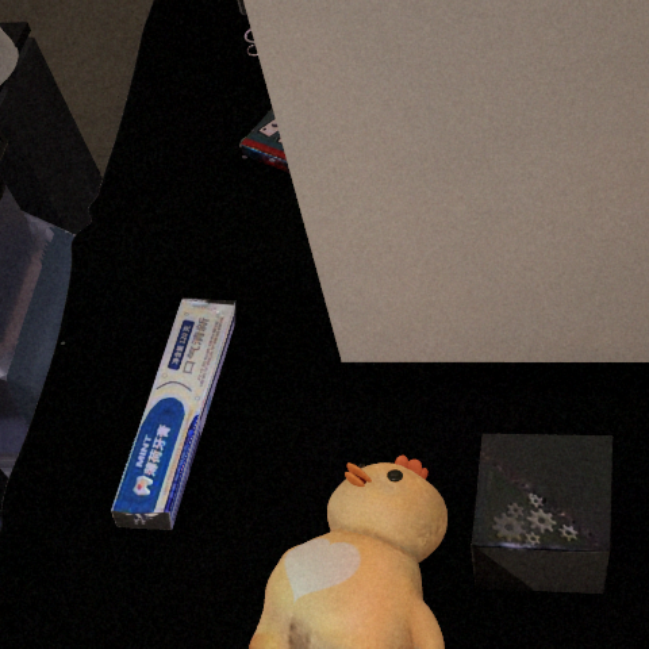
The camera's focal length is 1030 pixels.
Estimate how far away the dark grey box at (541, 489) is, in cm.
85.2
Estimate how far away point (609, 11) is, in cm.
60.1
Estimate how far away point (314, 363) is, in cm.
101.8
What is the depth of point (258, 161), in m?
1.194
